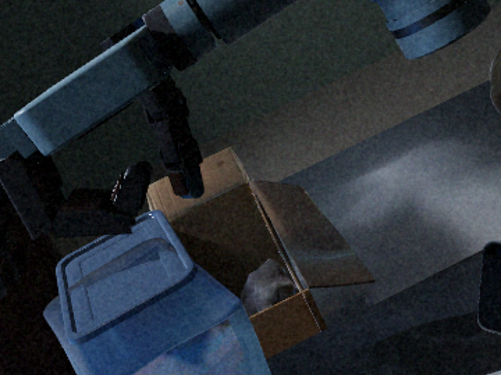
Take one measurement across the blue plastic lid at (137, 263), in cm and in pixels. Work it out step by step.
Physical size ≈ 10.2 cm
Edge pixels: (61, 307), (179, 240)
Apparent size = sqrt((179 - 61)^2 + (307 - 240)^2) = 136 px
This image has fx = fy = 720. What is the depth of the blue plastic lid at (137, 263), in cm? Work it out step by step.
Distance from the camera = focal length * physical size / apparent size = 720 * 10.2 / 136 = 54.0 cm
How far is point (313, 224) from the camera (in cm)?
136.9
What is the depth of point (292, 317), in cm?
111.7
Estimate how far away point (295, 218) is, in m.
1.387
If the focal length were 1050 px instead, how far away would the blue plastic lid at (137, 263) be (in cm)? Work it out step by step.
Distance from the camera = focal length * physical size / apparent size = 1050 * 10.2 / 136 = 78.8 cm
